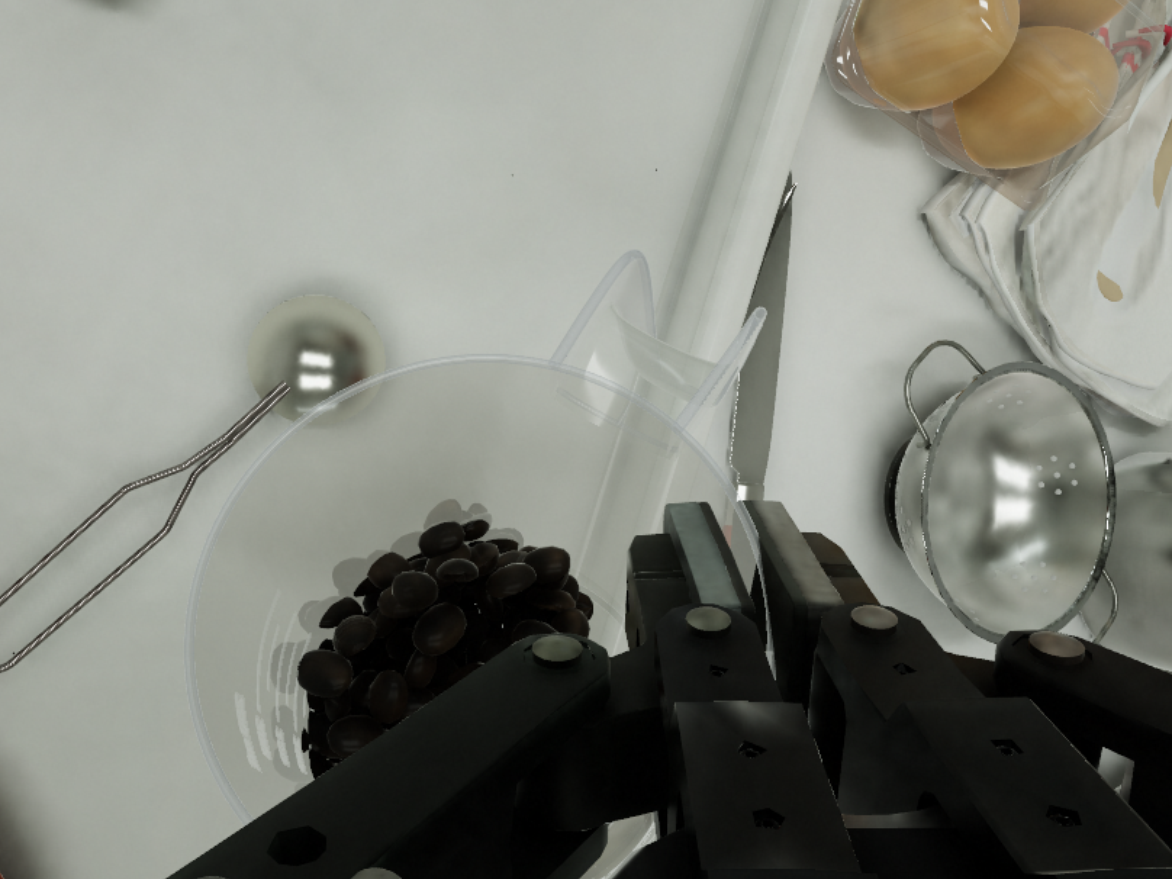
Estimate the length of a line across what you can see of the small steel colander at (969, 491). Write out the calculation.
Actual size ≈ 8.5 cm
Edges: (883, 491), (1116, 491)
Apparent size = 1116 - 883 = 233 px
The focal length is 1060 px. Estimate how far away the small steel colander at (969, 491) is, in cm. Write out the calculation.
Distance = focal length × actual size / apparent size = 1060 × 8.5 / 233 = 38.7 cm
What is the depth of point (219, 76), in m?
0.288
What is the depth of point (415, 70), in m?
0.311
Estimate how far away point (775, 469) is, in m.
0.374
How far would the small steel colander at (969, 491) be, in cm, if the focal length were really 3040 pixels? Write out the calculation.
Distance = focal length × actual size / apparent size = 3040 × 8.5 / 233 = 110.9 cm
